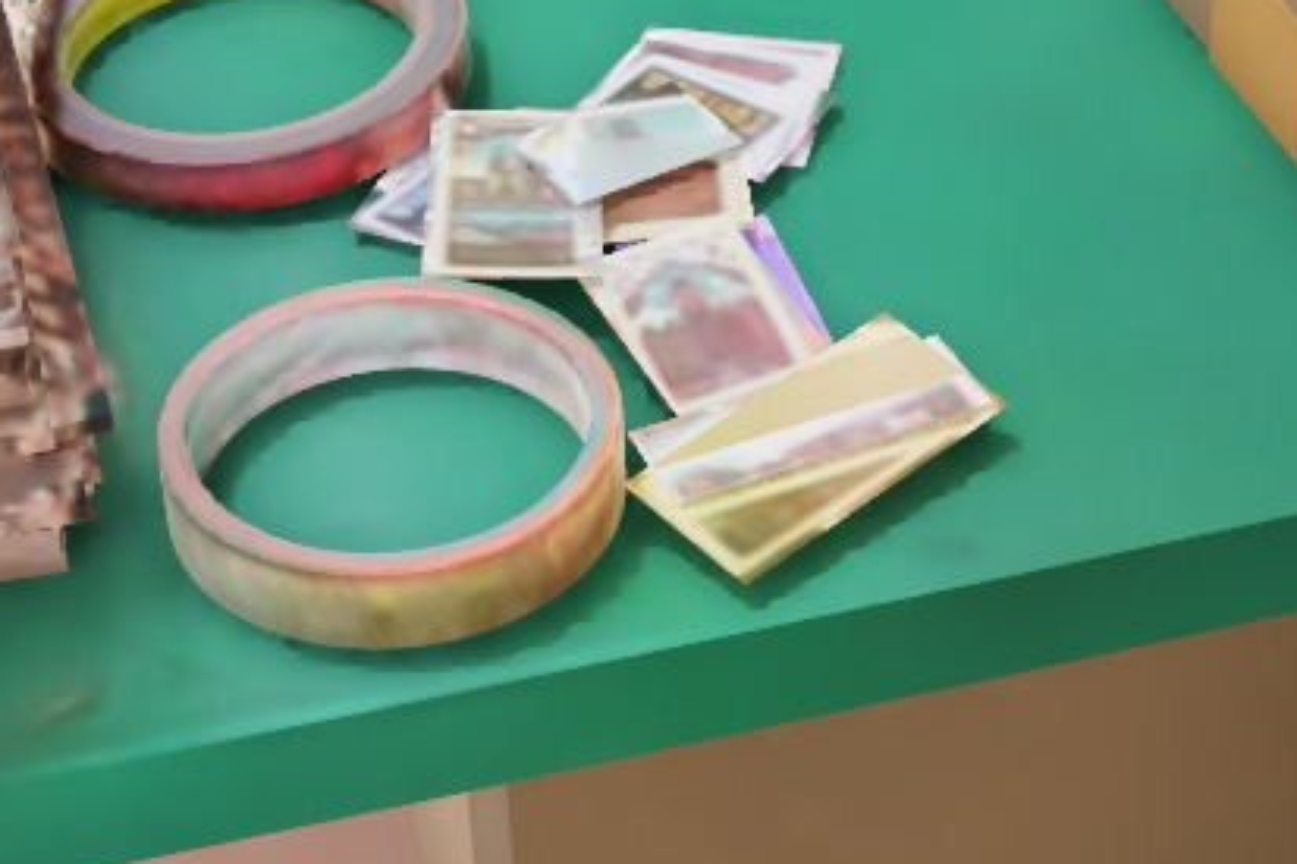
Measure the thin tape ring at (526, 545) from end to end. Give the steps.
Actual size ≈ 8.4 cm
Edge pixels: (163, 483), (624, 442)
Apparent size = √((624 - 163)² + (483 - 442)²) = 463 px
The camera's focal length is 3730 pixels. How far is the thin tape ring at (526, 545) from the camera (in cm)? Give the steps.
Distance = focal length × actual size / apparent size = 3730 × 8.4 / 463 = 67.7 cm
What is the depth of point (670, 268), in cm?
73.5
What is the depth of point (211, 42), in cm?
82.3
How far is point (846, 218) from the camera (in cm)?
76.2
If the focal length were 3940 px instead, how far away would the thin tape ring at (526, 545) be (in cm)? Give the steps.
Distance = focal length × actual size / apparent size = 3940 × 8.4 / 463 = 71.5 cm
